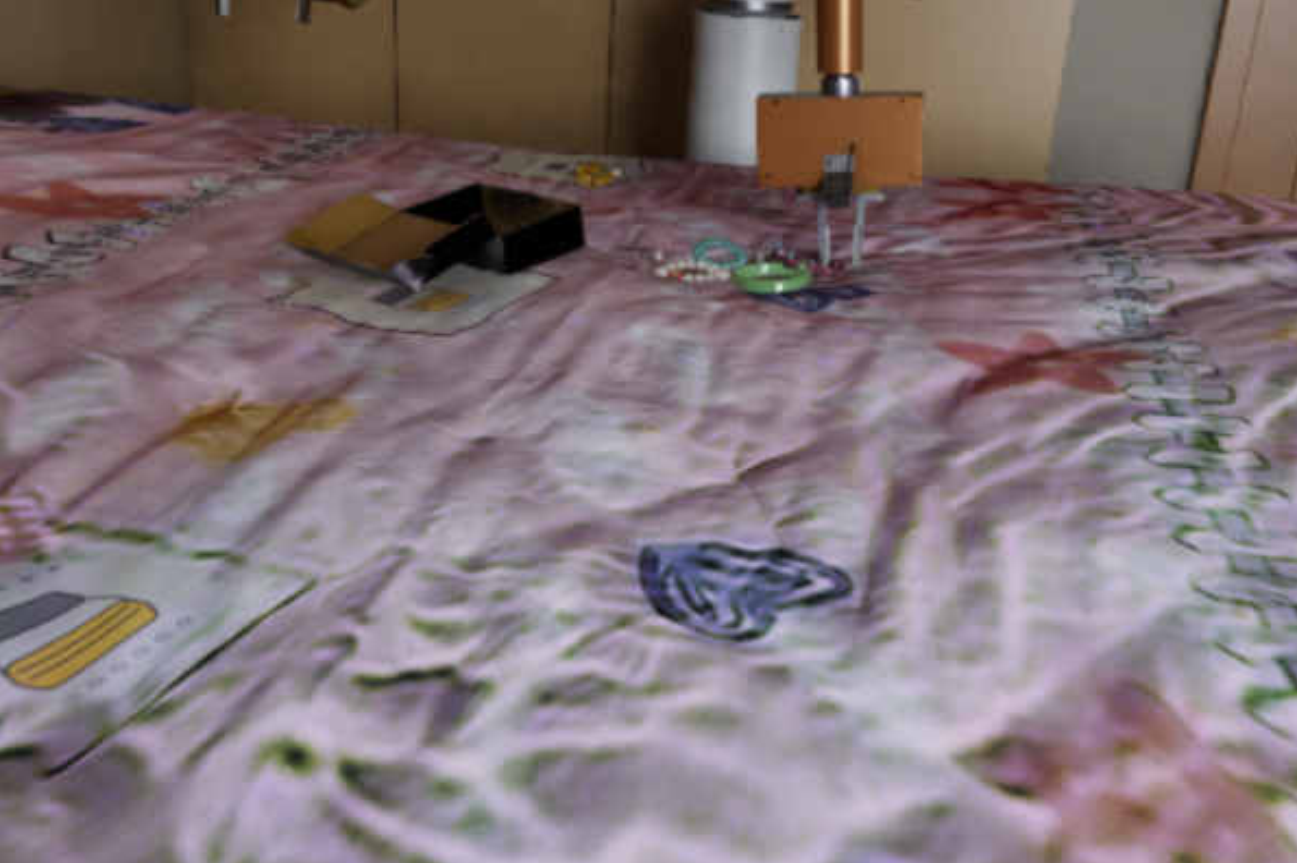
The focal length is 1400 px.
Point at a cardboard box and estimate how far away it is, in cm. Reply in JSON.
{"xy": [338, 236], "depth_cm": 132.5}
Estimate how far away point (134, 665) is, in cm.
66.8
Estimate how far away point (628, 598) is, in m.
0.729
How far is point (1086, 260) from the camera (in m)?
1.399
